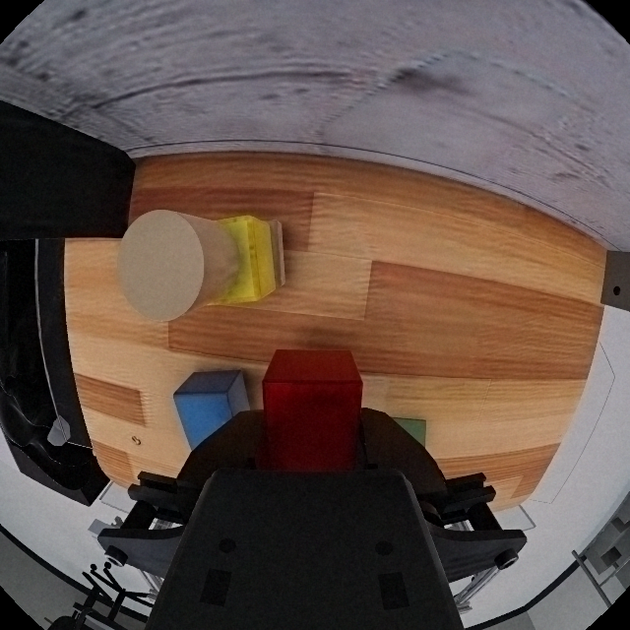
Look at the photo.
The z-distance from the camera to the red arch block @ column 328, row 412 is 8 cm.
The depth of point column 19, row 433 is 18 cm.
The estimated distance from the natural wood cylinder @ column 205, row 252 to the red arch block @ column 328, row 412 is 6 cm.
